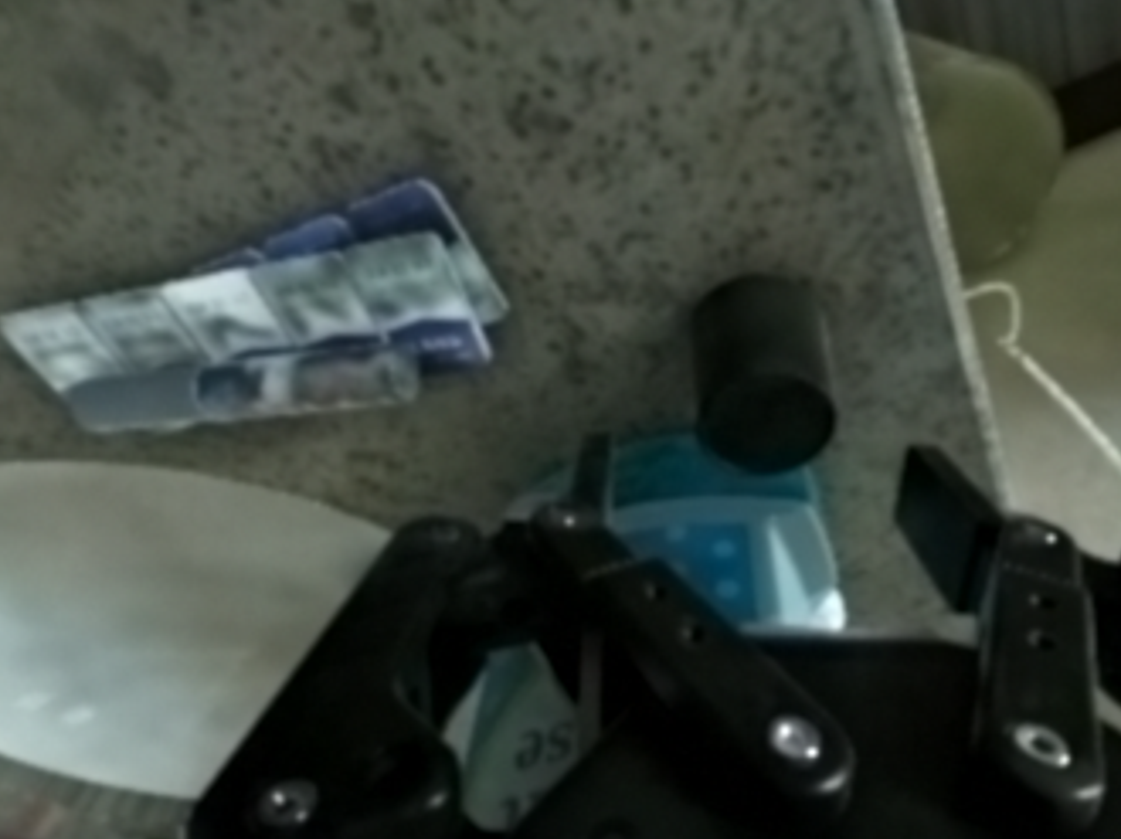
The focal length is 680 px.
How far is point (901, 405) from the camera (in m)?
0.238
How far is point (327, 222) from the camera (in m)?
0.190
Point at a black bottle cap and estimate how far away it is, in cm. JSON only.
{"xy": [735, 344], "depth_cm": 18.5}
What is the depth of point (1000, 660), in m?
0.082
